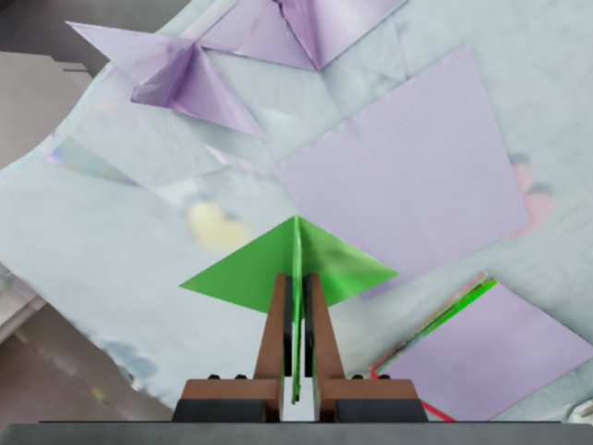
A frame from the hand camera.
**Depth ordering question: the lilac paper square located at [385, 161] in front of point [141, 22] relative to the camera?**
yep

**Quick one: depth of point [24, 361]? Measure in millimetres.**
Point [24, 361] sits about 577 mm away.

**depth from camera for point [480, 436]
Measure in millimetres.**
I'd estimate 71 mm.

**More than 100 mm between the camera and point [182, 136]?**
yep

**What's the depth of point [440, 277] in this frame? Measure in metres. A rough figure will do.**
Roughly 0.27 m from the viewpoint.

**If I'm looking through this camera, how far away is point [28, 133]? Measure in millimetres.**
Around 411 mm.

